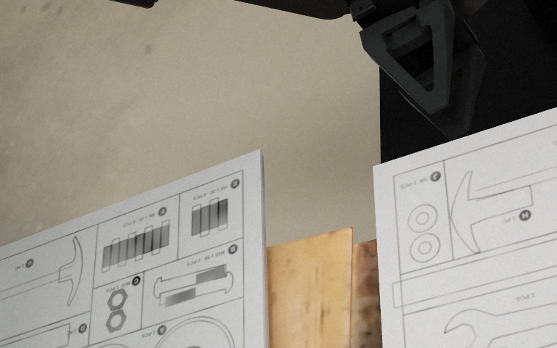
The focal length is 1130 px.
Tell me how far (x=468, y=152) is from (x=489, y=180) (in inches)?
1.18

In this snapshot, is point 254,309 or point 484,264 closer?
point 484,264

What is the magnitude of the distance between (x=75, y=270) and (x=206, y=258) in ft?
0.425

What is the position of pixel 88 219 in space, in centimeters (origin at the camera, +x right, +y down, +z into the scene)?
(-15.5, 3.7, 92.5)

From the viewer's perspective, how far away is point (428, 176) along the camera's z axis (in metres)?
0.781

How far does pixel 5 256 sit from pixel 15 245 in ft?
0.041

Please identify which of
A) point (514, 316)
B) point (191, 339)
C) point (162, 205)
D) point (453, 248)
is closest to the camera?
point (514, 316)

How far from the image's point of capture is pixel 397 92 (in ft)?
4.830

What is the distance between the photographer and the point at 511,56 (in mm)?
1404

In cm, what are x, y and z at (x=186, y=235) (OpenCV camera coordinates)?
(-7.0, 4.7, 85.6)

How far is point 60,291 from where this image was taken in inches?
35.41

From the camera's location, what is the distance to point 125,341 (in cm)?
83.5

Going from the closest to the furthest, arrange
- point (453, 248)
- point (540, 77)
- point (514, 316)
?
point (514, 316) → point (453, 248) → point (540, 77)

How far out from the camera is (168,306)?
830mm

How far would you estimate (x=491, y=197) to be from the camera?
74.5cm

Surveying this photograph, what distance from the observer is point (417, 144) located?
1.412m

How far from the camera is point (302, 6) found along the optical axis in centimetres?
93.5

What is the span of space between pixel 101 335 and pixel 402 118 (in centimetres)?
68.9

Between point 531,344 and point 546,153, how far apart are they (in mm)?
133

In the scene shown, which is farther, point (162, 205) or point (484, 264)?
point (162, 205)

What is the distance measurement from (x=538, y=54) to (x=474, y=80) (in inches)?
22.98

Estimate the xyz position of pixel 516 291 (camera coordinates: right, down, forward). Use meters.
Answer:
(0.147, 0.073, 0.701)
